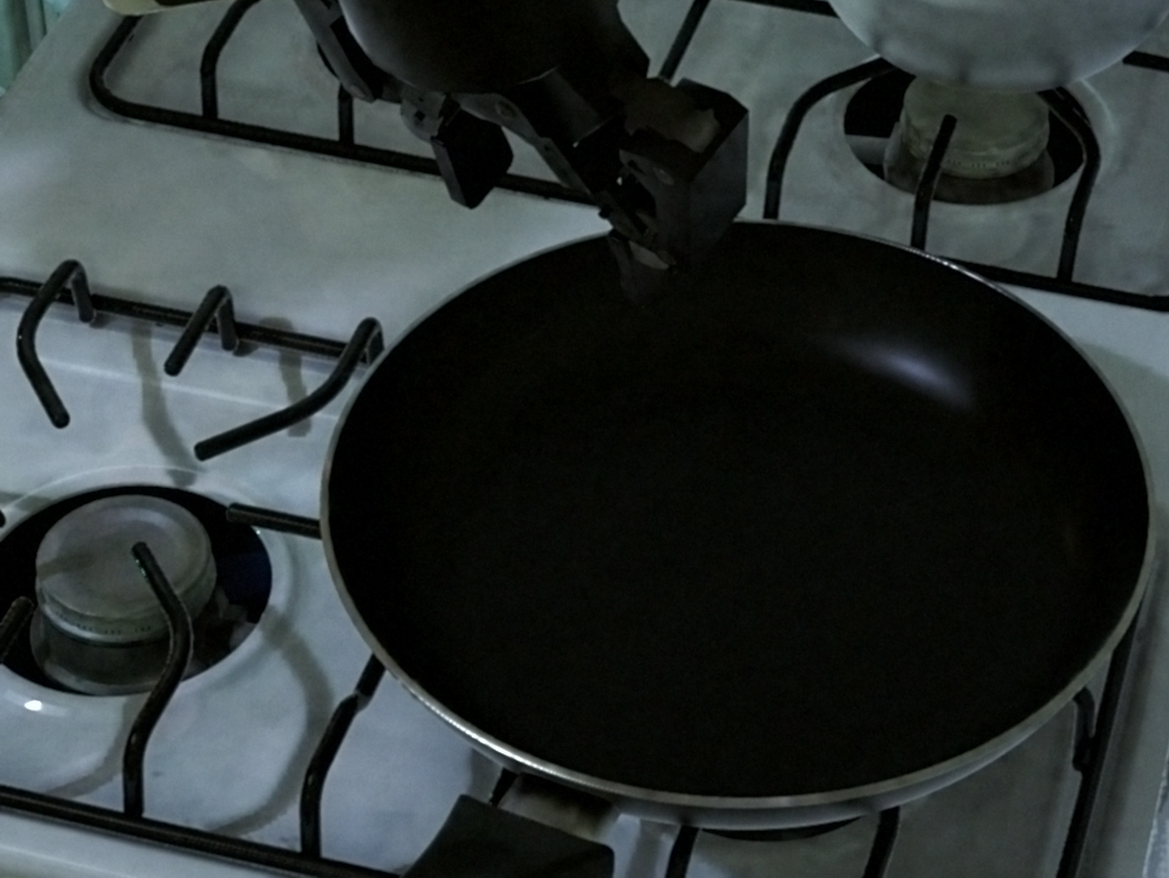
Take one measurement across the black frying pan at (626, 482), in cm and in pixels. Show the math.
Real span ≈ 26.3 cm
Opposite edges: (348, 614), (1138, 431)
Span in pixels = sqrt((1138 - 348)^2 + (614 - 431)^2) = 811 px
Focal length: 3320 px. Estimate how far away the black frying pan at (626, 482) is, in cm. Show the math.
Distance = focal length * real span / span in pixels = 3320 * 26.3 / 811 = 107.7 cm
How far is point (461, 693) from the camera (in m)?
1.033
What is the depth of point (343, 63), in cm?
92.6
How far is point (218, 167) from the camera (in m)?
1.291
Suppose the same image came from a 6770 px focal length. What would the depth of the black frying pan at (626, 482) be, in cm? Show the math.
Distance = focal length * real span / span in pixels = 6770 * 26.3 / 811 = 219.5 cm
